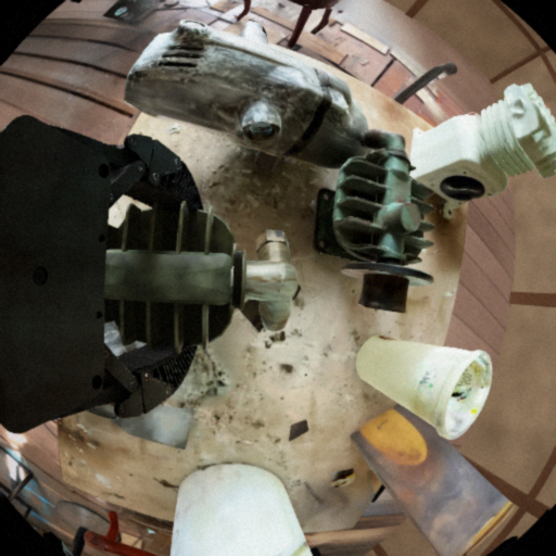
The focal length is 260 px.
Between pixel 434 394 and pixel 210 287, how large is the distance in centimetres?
21.9

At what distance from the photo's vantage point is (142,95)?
0.16 m

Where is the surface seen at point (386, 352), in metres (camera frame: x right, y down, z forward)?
(0.134, 0.092, 0.291)

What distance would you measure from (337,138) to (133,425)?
0.43 metres

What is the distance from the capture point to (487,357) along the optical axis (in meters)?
0.20

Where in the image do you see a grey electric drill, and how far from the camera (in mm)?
(229, 80), 170 mm

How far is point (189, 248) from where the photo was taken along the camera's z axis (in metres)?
0.17

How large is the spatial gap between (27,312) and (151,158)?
9.6 centimetres

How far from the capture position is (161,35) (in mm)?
151

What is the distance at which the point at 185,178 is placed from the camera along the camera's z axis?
146 millimetres

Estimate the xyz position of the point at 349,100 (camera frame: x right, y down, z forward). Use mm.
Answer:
(75, -186, 218)

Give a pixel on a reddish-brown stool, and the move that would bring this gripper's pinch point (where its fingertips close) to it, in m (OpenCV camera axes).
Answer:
(327, 3), offset (0.369, -1.673, 0.712)

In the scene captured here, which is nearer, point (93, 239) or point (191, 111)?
point (93, 239)

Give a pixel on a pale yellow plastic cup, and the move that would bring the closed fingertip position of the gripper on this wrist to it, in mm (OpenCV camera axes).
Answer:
[433, 395], offset (214, 111, 2)

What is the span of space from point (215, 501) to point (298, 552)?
4.57 inches

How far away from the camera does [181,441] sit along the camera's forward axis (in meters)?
0.29

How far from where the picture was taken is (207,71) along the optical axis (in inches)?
6.21

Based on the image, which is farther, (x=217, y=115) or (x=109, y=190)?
(x=217, y=115)

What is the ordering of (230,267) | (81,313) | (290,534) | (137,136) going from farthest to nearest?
(290,534)
(230,267)
(137,136)
(81,313)

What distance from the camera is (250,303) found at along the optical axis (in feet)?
1.02
